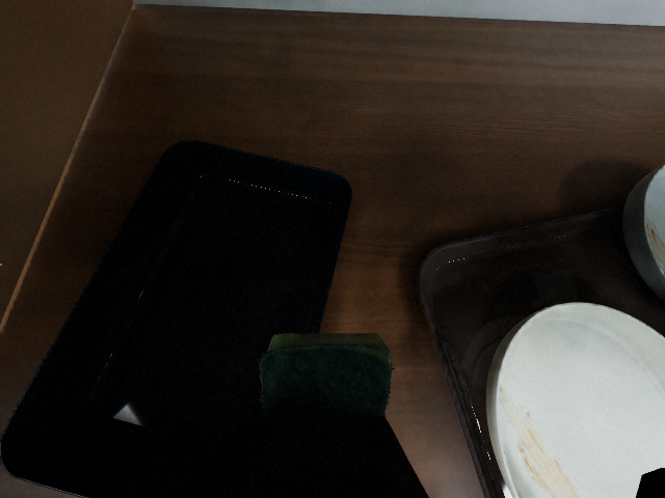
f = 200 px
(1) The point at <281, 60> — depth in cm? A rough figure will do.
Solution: 30
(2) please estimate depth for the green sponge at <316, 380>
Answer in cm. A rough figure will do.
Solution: 8
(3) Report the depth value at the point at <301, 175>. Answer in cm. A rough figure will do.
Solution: 21
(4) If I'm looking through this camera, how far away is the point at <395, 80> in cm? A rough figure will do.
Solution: 29
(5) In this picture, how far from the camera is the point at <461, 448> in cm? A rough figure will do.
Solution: 18
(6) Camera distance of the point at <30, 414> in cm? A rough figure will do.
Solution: 14
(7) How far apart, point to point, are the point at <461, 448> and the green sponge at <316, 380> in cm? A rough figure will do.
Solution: 19
